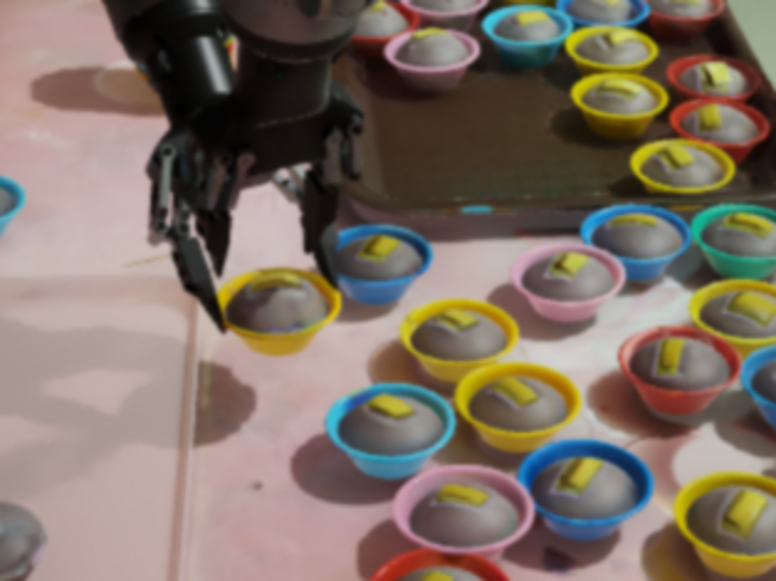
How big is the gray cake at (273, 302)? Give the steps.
Actual span ≈ 6.1 cm
Edges: (227, 302), (328, 302)
Apparent span = 328 - 227 = 101 px
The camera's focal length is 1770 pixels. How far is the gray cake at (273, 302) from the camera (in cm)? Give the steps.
Depth = focal length × actual span / apparent span = 1770 × 6.1 / 101 = 106.9 cm
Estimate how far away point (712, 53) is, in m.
1.503
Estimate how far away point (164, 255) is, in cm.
123.6
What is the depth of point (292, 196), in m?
1.099
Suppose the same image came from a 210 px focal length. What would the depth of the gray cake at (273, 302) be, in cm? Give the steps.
Depth = focal length × actual span / apparent span = 210 × 6.1 / 101 = 12.7 cm
